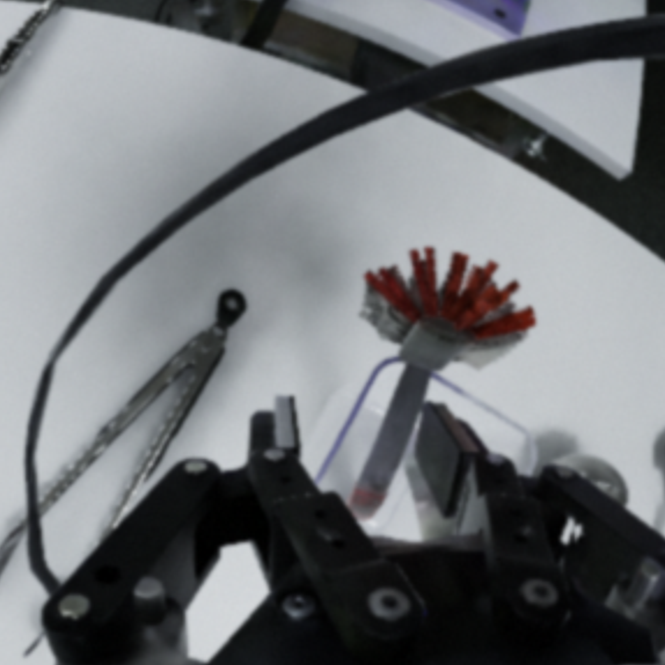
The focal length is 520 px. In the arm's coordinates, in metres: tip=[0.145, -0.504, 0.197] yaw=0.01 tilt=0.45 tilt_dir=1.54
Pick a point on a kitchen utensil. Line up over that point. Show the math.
Kitchen utensil: pixel (432, 313)
Spot straight below the gripper: (292, 423)
Error right in the picture ≈ 0.035 m
Error up in the picture ≈ 0.045 m
Picture right, in the arm's axes = (cos(yaw), sin(yaw)) = (cos(0.01), sin(0.01)) = (1.000, 0.010)
Picture up, in the arm's axes = (-sin(yaw), cos(yaw)) = (-0.010, 1.000)
Move = error right × picture right + error up × picture up = 0.035 × (1.000, 0.010) + 0.045 × (-0.010, 1.000) = (0.035, 0.045) m
New position = tip + move = (0.145, -0.504) + (0.035, 0.045) = (0.180, -0.459) m
Length of the move = √(0.035² + 0.045²) = 0.057 m
Lined up to begin with (within 0.02 m)? 0.057 ≥ 0.02, so no
